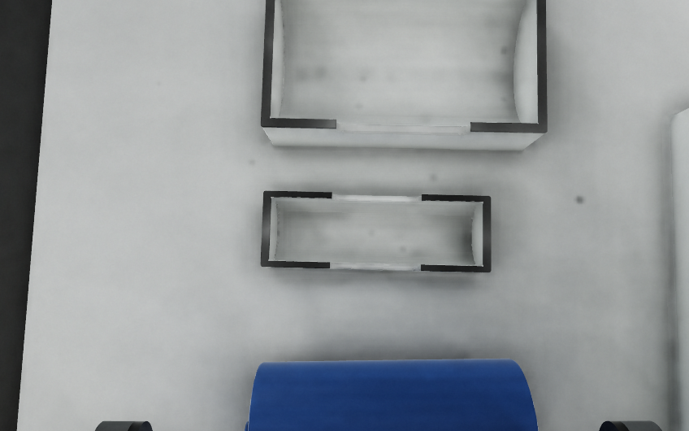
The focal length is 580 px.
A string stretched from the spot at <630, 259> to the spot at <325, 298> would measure seventy-nine millimetres.
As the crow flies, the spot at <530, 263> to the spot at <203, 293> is eighty-five millimetres.
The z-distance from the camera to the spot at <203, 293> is one hundred fifty-one millimetres.
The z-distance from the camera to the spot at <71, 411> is one hundred forty-eight millimetres.
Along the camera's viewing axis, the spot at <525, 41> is one hundred forty-five millimetres out.
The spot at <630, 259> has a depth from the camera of one hundred fifty millimetres.
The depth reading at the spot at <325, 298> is one hundred fifty millimetres.
